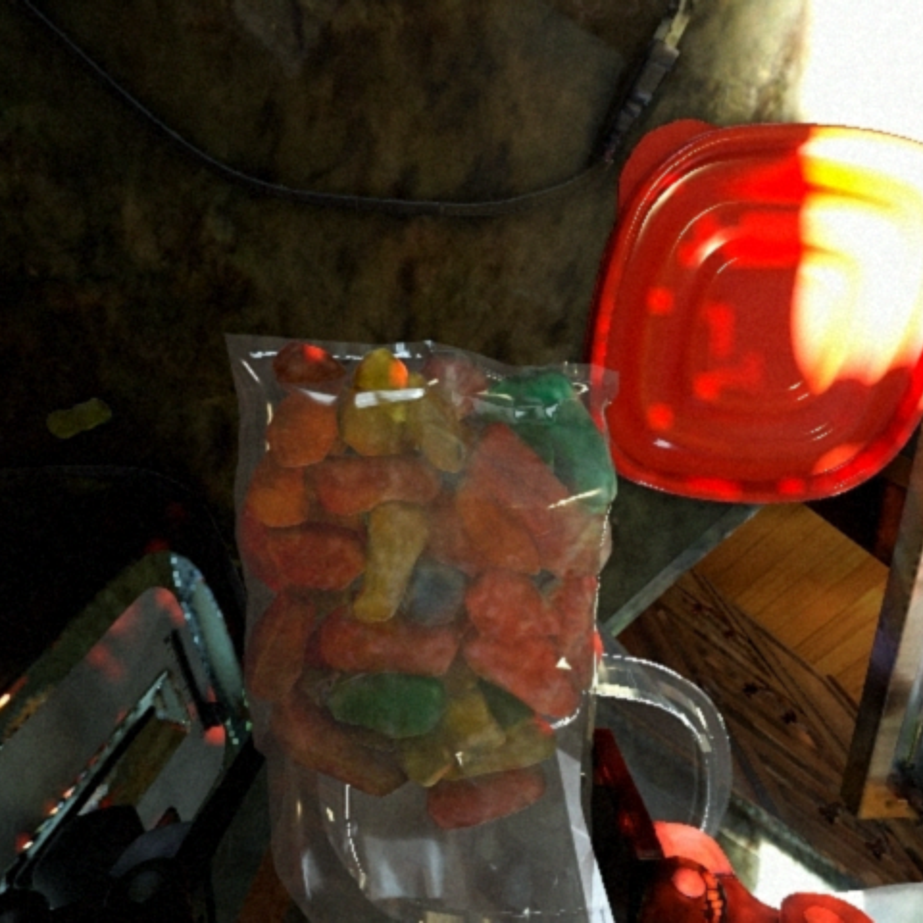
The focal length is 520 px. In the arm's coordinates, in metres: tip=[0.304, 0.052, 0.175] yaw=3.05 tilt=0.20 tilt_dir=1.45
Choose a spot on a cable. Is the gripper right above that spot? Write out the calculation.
Cable: pixel (654, 54)
Where the gripper would land: (447, 512)
Error right in the image: about 0.072 m
Error up in the image: about 0.186 m
Image right, in the arm's axes = (cos(yaw), sin(yaw)) = (cos(3.05), sin(3.05)) = (-0.996, 0.091)
Image up, in the arm's axes = (-sin(yaw), cos(yaw)) = (-0.091, -0.996)
Move = error right * image right + error up * image up = 0.072 * (-0.996, 0.091) + 0.186 * (-0.091, -0.996) = (-0.089, -0.179) m
Goal = tip + move = (0.304, 0.052) + (-0.089, -0.179) = (0.215, -0.127) m
Distance to move = sqrt((-0.089)^2 + (-0.179)^2) = 0.200 m
Lined up (within 0.02 m)? 0.200 >= 0.02, so no
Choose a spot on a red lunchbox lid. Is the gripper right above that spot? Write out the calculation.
Red lunchbox lid: pixel (848, 316)
Where the gripper would land: (447, 512)
Error right in the image: about 0.175 m
Error up in the image: about 0.098 m
Image right, in the arm's axes = (cos(yaw), sin(yaw)) = (cos(3.05), sin(3.05)) = (-0.996, 0.091)
Image up, in the arm's axes = (-sin(yaw), cos(yaw)) = (-0.091, -0.996)
Move = error right * image right + error up * image up = 0.175 * (-0.996, 0.091) + 0.098 * (-0.091, -0.996) = (-0.183, -0.082) m
Goal = tip + move = (0.304, 0.052) + (-0.183, -0.082) = (0.121, -0.030) m
Distance to move = sqrt((-0.183)^2 + (-0.082)^2) = 0.201 m
Lined up (within 0.02 m)? 0.201 >= 0.02, so no
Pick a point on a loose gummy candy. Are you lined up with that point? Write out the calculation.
Loose gummy candy: pixel (93, 408)
Where the gripper would land: (447, 512)
Error right in the image: about -0.164 m
Error up in the image: about 0.055 m
Image right, in the arm's axes = (cos(yaw), sin(yaw)) = (cos(3.05), sin(3.05)) = (-0.996, 0.091)
Image up, in the arm's axes = (-sin(yaw), cos(yaw)) = (-0.091, -0.996)
Move = error right * image right + error up * image up = -0.164 * (-0.996, 0.091) + 0.055 * (-0.091, -0.996) = (0.158, -0.070) m
Goal = tip + move = (0.304, 0.052) + (0.158, -0.070) = (0.462, -0.018) m
Distance to move = sqrt(0.158^2 + (-0.070)^2) = 0.173 m
Lined up (within 0.02 m)? 0.173 >= 0.02, so no
